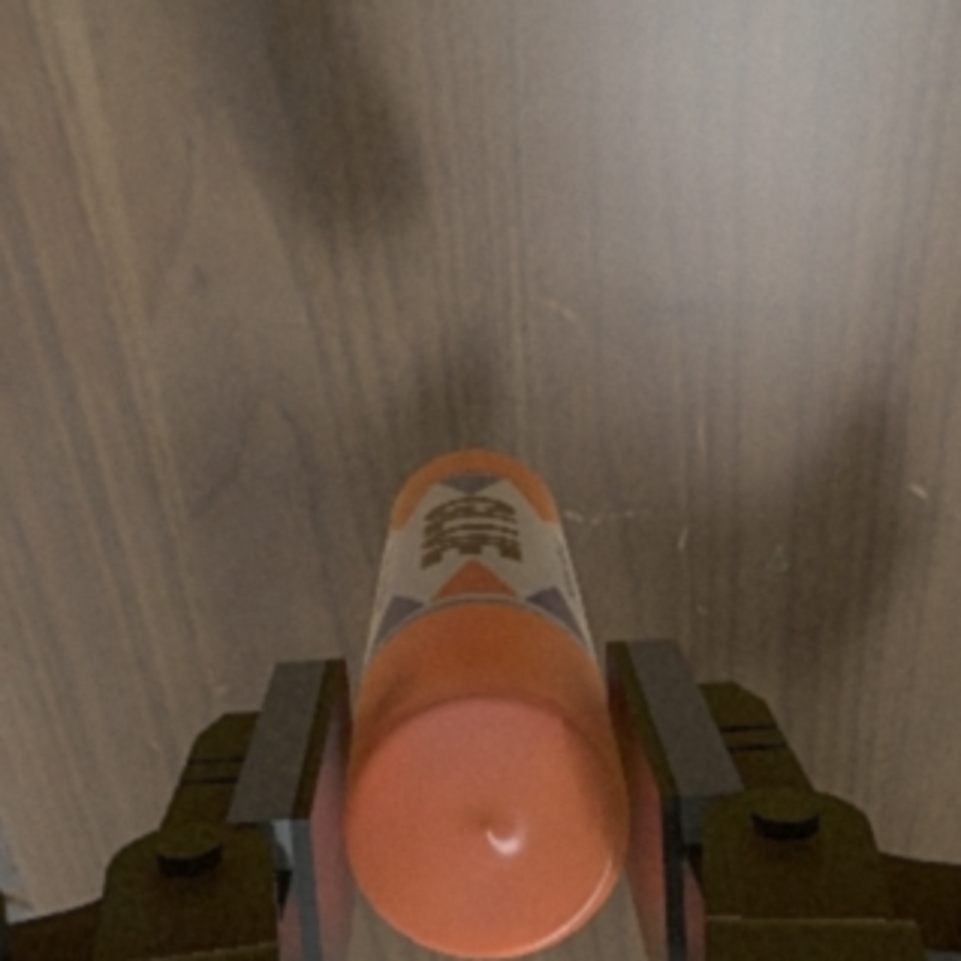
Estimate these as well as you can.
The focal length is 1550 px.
Input: Before I pick it up, is the orange cap at pixel 483,811 wider than 1.1cm? Return a boolean.
Output: True
